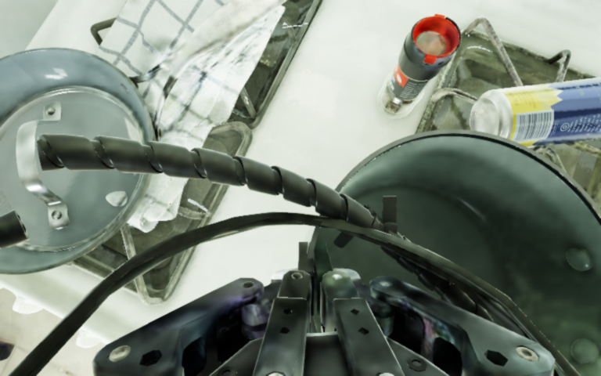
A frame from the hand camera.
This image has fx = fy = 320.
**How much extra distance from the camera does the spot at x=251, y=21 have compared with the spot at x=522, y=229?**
4.4cm.

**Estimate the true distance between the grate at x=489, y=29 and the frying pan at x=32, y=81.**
48.0cm.

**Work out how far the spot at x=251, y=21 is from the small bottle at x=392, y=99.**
15.9cm.

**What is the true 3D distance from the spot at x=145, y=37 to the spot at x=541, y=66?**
45.4cm.

